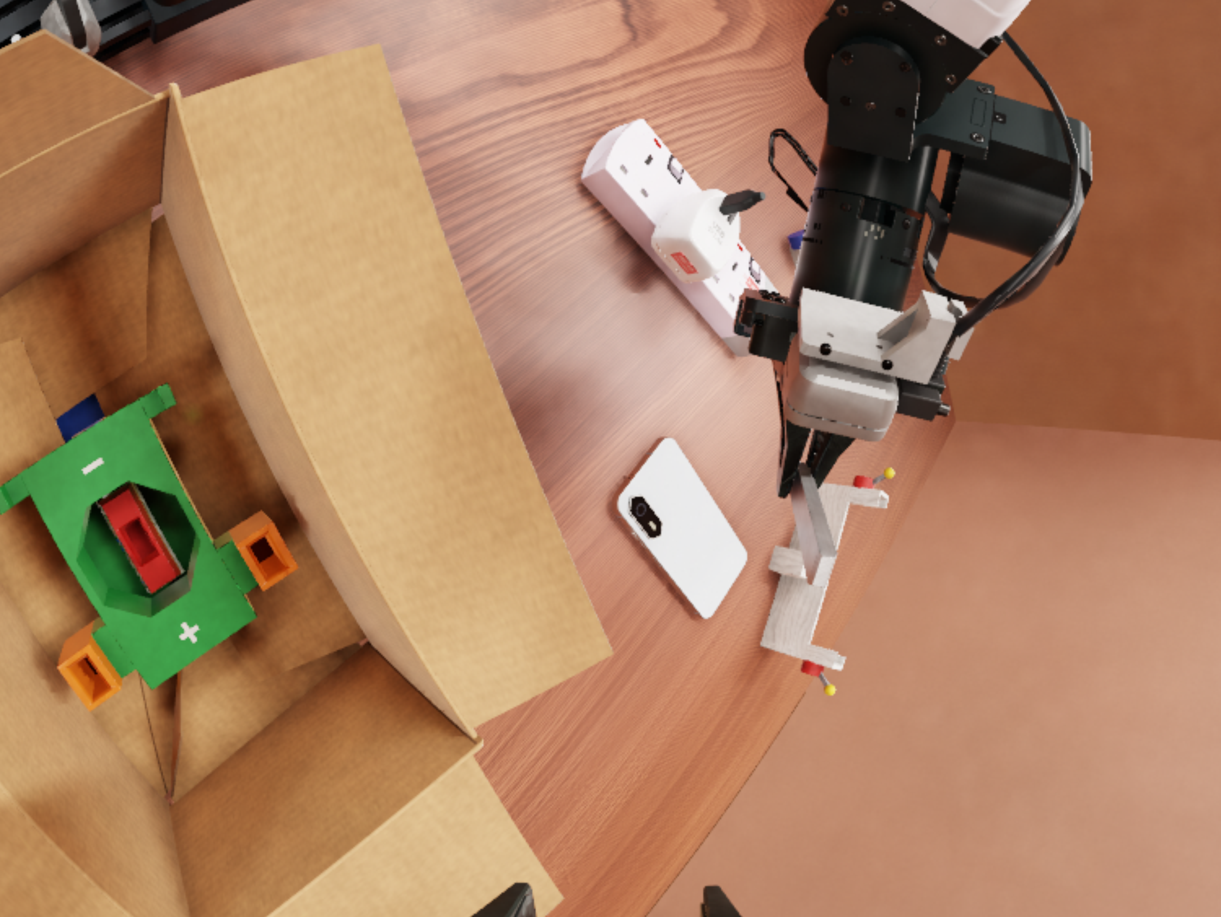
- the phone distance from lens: 45.6 cm.
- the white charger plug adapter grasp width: 5.1 cm.
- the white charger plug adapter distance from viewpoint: 39.3 cm.
